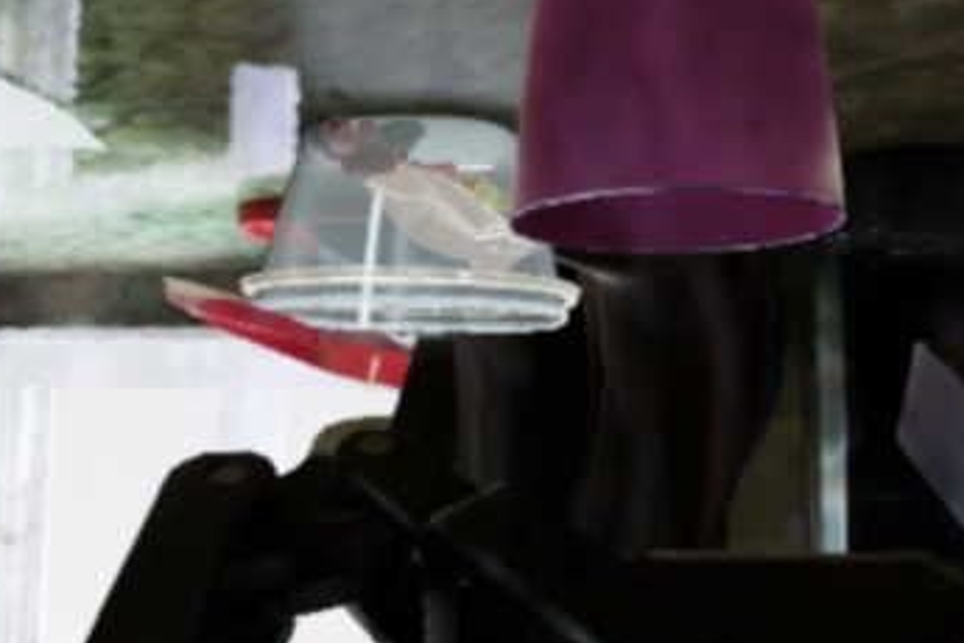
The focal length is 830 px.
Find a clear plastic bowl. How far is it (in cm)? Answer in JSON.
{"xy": [398, 219], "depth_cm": 35.2}
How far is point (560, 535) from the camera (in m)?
0.089
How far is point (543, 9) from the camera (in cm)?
18.7
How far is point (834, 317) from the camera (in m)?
0.469
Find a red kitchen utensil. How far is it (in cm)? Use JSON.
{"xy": [359, 362], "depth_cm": 32.6}
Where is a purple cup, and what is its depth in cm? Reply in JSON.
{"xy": [722, 51], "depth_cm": 16.2}
